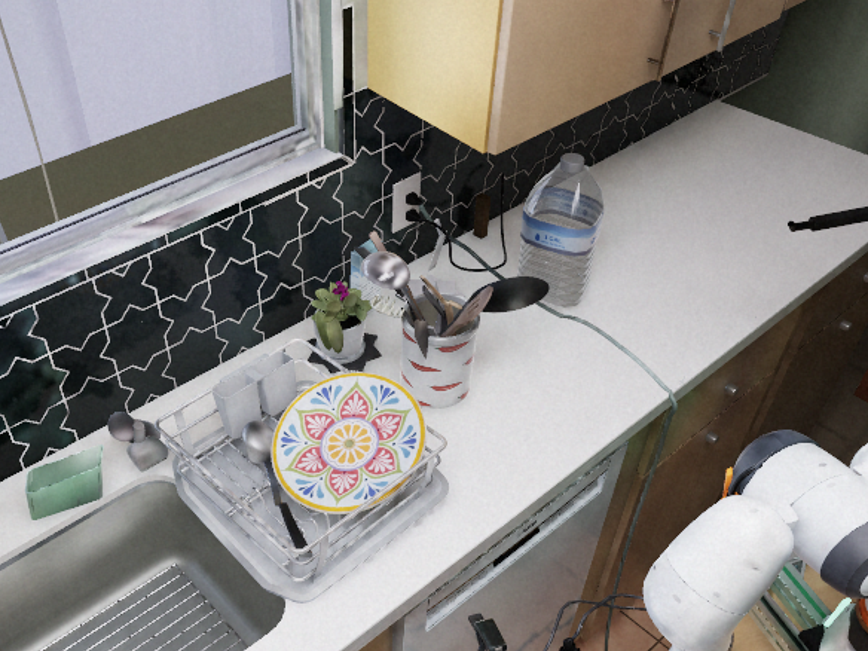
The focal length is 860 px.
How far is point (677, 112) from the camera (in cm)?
238.6
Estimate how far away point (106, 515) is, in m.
1.492
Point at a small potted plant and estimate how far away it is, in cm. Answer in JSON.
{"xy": [342, 327], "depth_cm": 165.8}
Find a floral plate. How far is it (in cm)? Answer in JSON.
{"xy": [369, 415], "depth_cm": 144.9}
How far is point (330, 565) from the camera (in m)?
1.365
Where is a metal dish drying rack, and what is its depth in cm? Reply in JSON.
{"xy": [248, 510], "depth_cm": 128.6}
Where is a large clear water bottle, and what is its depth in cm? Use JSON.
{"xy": [571, 232], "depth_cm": 169.2}
